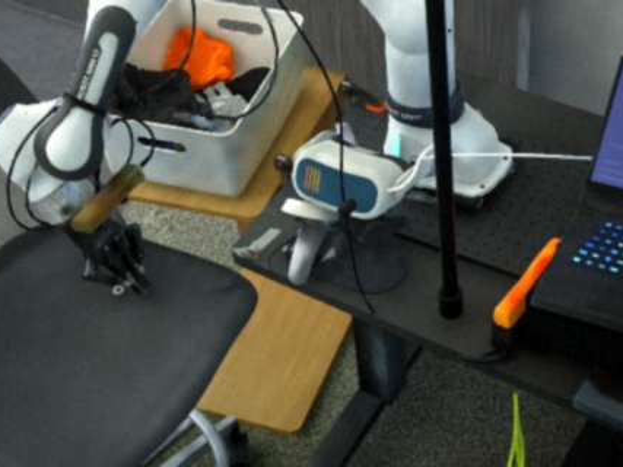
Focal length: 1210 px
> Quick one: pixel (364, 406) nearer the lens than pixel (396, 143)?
no
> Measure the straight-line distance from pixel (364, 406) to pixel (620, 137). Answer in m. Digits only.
0.99
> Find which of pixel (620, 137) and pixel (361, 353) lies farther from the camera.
pixel (361, 353)
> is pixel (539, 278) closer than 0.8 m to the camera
no
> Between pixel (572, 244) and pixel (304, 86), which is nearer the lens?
pixel (572, 244)
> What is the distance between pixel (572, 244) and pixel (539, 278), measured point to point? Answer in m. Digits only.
0.08
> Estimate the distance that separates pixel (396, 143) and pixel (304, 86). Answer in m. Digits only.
0.49
